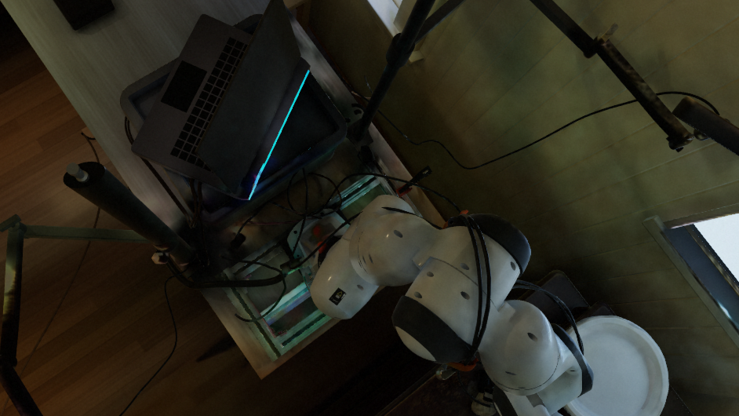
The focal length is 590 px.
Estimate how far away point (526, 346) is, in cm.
75.8
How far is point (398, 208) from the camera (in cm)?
107.8
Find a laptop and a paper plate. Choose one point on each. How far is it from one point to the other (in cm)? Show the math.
Laptop: pixel (234, 96), depth ≈ 107.7 cm
Paper plate: pixel (613, 357), depth ≈ 134.9 cm
Offset in the image plane ≈ 98.2 cm
Depth offset = 134.9 − 107.7 = 27.2 cm
Total distance = √(offset in the image plane² + depth offset²) = √(98.2² + 27.2²) = 101.9 cm
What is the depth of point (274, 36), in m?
1.15
